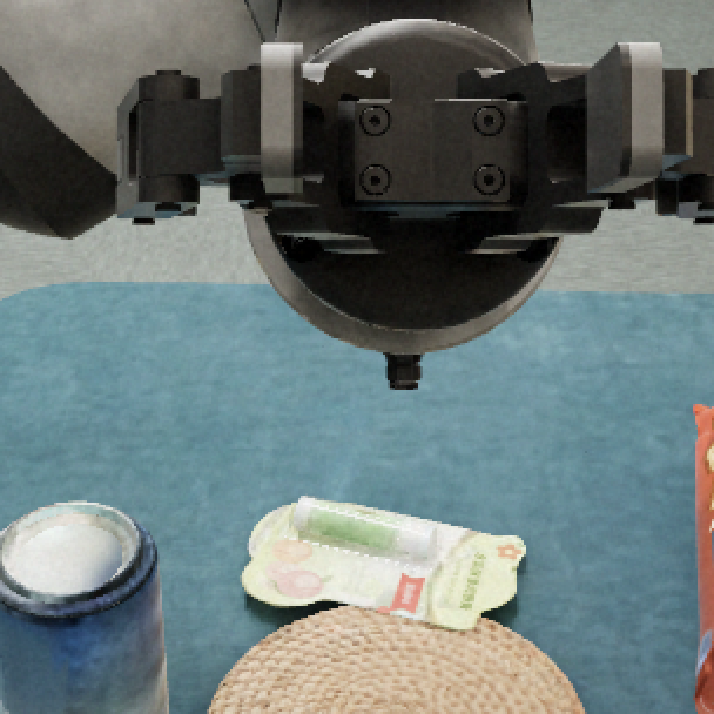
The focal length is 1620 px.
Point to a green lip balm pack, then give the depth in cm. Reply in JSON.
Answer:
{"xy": [327, 569], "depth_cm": 74.9}

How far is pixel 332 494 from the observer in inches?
31.73

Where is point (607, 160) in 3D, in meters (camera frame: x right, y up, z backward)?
(0.042, 0.033, -0.274)

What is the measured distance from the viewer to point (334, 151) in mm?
323

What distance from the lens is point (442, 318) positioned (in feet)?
1.260

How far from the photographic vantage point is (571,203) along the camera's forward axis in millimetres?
310

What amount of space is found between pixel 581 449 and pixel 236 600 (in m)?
0.206

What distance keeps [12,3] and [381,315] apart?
0.170 meters

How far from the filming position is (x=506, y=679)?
0.690 m

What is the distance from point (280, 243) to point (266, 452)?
0.457 metres

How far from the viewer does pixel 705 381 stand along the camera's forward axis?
89.3cm

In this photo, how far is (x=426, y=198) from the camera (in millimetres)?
330

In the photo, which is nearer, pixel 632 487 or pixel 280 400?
pixel 632 487

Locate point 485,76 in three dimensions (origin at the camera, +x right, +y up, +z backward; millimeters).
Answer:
(27, 60, -344)

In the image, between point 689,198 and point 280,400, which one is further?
point 280,400

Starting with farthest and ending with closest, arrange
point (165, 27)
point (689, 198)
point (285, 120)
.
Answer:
point (165, 27) → point (689, 198) → point (285, 120)

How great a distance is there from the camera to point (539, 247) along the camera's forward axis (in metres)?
0.390

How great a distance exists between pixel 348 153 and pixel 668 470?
0.531 metres
